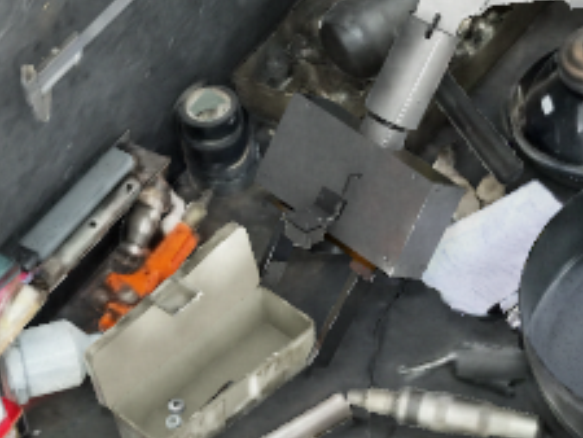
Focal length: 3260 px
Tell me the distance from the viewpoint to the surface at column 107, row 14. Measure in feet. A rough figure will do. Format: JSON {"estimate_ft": 9}
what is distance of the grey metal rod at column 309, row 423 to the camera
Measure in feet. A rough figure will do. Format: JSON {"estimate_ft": 9}
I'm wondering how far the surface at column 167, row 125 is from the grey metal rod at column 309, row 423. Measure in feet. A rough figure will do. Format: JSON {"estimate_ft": 1}
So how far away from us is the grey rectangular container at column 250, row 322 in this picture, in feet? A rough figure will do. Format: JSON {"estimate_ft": 9}
